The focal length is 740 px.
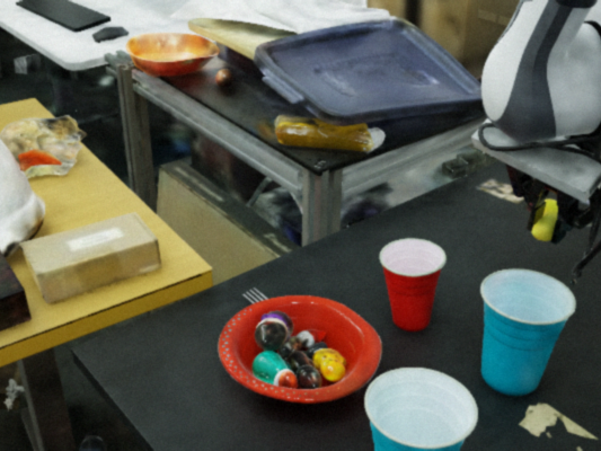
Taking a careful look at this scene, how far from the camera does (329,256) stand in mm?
1059

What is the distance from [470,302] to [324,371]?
0.859 ft

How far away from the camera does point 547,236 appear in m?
0.898

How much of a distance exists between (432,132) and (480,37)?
0.968 feet

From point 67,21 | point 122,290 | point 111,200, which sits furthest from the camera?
point 67,21

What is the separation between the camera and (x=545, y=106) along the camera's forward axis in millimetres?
618

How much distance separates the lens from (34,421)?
1.443 metres

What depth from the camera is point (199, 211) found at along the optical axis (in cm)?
137.3

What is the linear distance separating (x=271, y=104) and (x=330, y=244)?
14.08 inches

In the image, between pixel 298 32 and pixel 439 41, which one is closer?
pixel 298 32

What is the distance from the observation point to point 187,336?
0.906 meters

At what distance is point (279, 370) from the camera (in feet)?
2.609

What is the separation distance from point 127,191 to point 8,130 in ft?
0.710

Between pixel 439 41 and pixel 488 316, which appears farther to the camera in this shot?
pixel 439 41

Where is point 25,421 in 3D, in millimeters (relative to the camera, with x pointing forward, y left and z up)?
(1712, 644, -458)

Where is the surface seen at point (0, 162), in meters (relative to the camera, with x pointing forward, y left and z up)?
(0.935, 0.384, 0.080)

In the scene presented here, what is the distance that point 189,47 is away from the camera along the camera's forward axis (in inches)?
60.05
